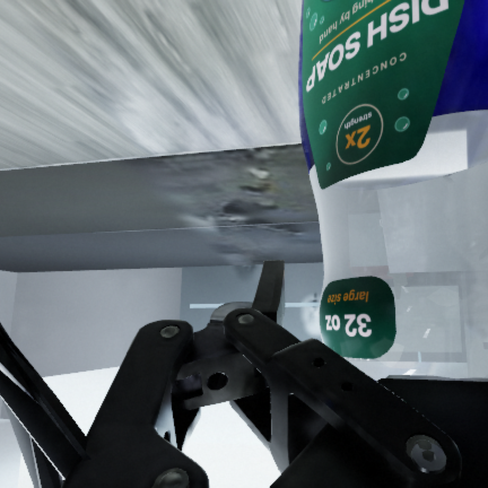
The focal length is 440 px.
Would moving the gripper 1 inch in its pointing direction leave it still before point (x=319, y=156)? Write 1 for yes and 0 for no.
0
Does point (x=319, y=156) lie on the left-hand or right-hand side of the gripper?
left
